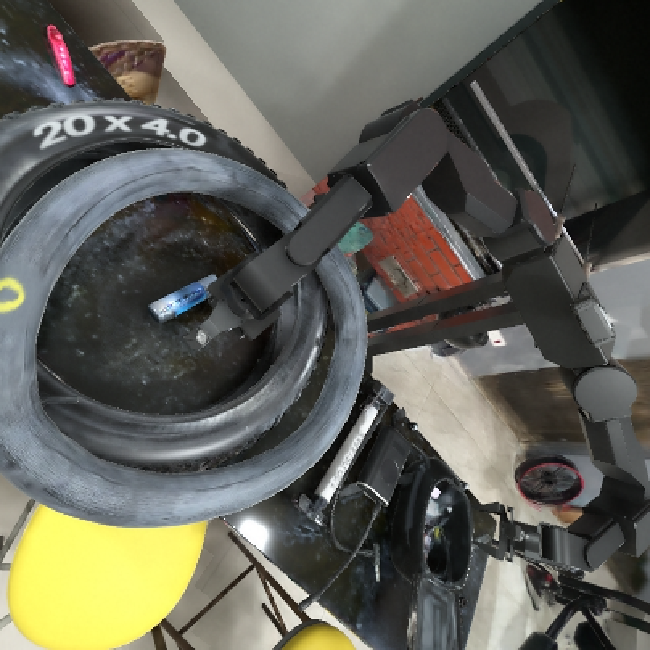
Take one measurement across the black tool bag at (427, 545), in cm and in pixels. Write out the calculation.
Real size ≈ 16.5 cm
Edge pixels: (391, 545), (472, 545)
Apparent size = 472 − 391 = 81 px
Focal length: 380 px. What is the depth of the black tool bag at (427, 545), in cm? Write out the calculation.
Distance from the camera = focal length × real size / apparent size = 380 × 16.5 / 81 = 77.4 cm
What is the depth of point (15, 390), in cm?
36.6
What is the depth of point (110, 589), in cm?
71.9
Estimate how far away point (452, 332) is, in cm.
114.2
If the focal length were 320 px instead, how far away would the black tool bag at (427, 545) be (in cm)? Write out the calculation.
Distance from the camera = focal length × real size / apparent size = 320 × 16.5 / 81 = 65.2 cm
